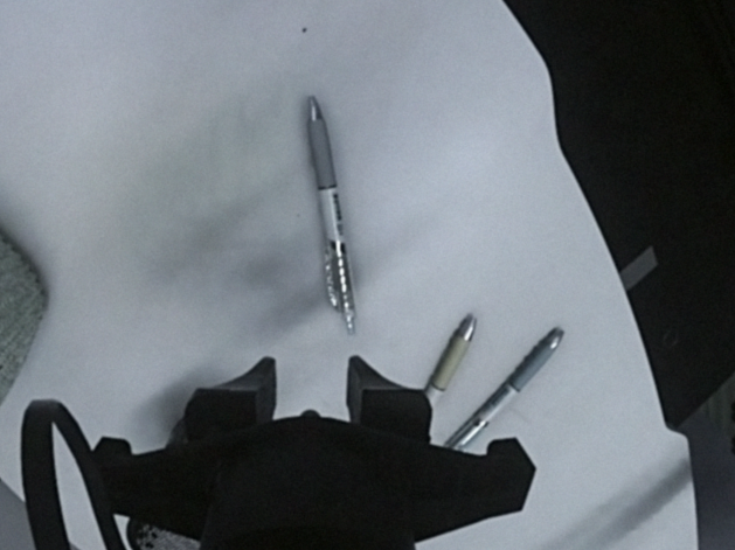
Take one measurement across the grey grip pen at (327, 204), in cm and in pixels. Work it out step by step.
Real size ≈ 15.0 cm
Edge pixels: (310, 95), (348, 336)
Apparent size = √((348 − 310)² + (336 − 95)²) = 244 px
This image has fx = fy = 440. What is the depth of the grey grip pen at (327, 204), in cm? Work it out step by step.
Distance from the camera = focal length × real size ÷ apparent size = 440 × 15.0 ÷ 244 = 27.0 cm
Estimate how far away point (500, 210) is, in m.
0.264
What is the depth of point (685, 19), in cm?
24.2
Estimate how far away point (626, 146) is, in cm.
27.9
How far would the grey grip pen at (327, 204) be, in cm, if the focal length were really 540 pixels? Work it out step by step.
Distance from the camera = focal length × real size ÷ apparent size = 540 × 15.0 ÷ 244 = 33.2 cm
